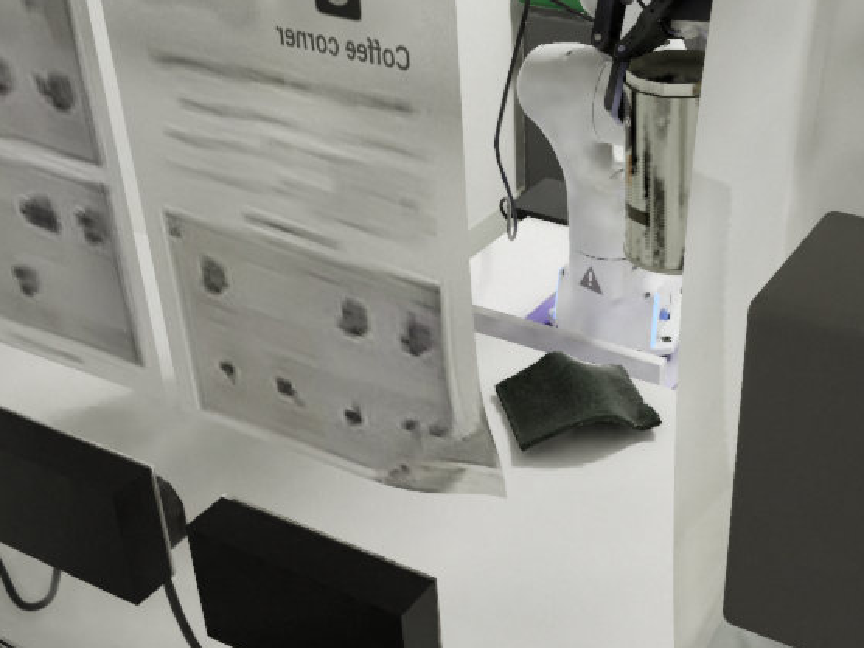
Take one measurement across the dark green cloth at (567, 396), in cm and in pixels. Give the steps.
Real size ≈ 13.6 cm
Endpoints: (503, 407), (635, 385)
Apparent size = √((635 − 503)² + (407 − 385)²) = 134 px
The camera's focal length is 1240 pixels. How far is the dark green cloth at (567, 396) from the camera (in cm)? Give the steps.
Distance from the camera = focal length × real size / apparent size = 1240 × 13.6 / 134 = 125.9 cm
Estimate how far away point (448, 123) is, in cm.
51.7
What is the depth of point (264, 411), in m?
0.666
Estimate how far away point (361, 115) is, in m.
0.539
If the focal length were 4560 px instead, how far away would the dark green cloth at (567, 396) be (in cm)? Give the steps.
Distance from the camera = focal length × real size / apparent size = 4560 × 13.6 / 134 = 462.8 cm
